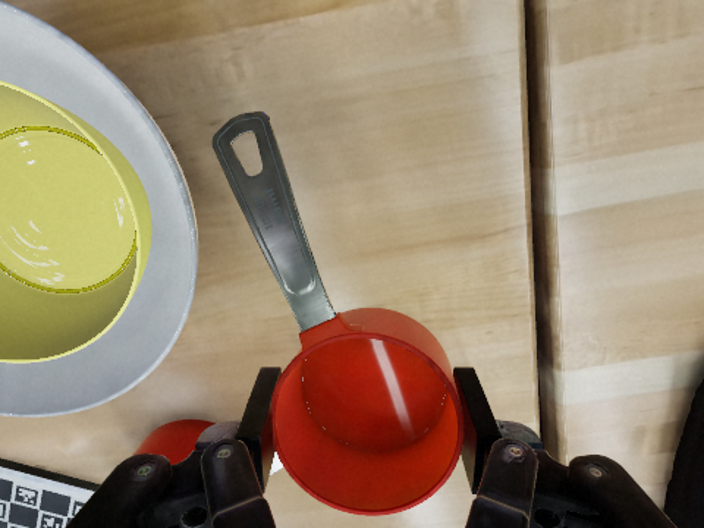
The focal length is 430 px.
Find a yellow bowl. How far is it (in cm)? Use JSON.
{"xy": [50, 232], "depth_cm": 21.5}
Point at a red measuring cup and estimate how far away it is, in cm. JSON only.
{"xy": [343, 417], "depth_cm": 17.0}
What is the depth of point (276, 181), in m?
0.133
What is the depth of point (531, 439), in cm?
12.4
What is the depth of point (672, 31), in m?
0.216
